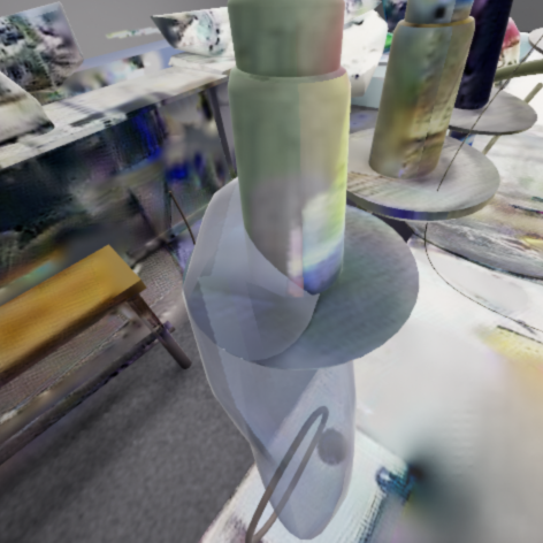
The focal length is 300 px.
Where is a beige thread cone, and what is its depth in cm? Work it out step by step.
Location: (423, 74)
Endpoints: (385, 71), (457, 91)
Size in pixels = sqrt((457 - 385)^2 + (91 - 71)^2) = 75 px
True size: about 4.8 cm
Distance from the camera = focal length * true size / size in pixels = 300 * 4.8 / 75 = 19.2 cm
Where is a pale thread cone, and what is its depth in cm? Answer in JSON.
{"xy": [273, 84], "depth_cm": 8.6}
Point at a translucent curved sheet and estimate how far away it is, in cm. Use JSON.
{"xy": [297, 352], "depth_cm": 13.6}
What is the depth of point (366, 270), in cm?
16.9
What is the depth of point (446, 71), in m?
0.181
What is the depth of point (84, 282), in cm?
97.3
